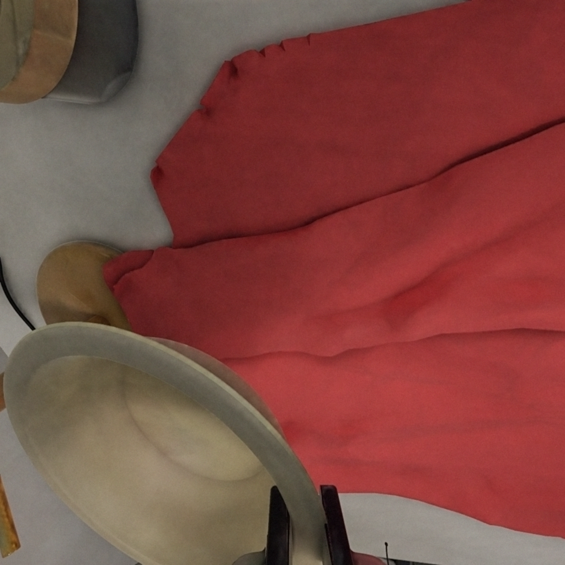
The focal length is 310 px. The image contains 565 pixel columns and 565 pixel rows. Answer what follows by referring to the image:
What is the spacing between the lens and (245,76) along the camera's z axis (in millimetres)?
185

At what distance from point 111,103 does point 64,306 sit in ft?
0.65

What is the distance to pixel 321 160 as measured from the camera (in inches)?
7.70

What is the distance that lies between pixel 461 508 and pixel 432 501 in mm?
23

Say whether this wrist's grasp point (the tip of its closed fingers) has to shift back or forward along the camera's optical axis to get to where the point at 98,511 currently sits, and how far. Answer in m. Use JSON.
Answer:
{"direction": "forward", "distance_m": 0.041}

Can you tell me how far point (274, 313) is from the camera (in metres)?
0.24

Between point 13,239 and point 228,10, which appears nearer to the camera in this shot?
point 228,10

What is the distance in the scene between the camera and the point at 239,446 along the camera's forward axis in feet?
0.54

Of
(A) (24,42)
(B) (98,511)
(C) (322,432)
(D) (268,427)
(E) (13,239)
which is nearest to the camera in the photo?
(D) (268,427)

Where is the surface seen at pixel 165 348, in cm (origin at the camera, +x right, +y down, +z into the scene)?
(-3.7, 2.1, 9.9)

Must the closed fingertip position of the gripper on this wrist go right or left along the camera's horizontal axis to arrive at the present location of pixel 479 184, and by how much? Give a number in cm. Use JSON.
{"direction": "right", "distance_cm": 9.8}

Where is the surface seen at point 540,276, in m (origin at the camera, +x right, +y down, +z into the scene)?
(0.146, -0.004, 0.175)

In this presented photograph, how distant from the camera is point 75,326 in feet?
0.35

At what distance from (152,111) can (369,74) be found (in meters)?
0.15

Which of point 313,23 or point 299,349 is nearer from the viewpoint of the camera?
point 313,23

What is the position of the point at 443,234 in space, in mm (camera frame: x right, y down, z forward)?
(95, -28, 182)

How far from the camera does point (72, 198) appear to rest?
267mm

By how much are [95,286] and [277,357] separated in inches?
7.05

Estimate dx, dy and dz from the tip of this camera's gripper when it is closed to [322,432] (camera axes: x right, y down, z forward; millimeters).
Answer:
(27, 40, 145)

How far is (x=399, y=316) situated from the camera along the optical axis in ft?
0.65

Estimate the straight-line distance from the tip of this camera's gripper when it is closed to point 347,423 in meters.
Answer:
0.15

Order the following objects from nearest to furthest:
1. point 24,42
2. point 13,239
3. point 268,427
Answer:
point 268,427, point 24,42, point 13,239

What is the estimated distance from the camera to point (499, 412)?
0.732 ft

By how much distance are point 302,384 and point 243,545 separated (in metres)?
0.12

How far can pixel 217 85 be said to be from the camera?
18.6 centimetres

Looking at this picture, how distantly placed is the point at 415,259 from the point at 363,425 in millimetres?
151

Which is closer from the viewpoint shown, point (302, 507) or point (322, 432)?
point (302, 507)
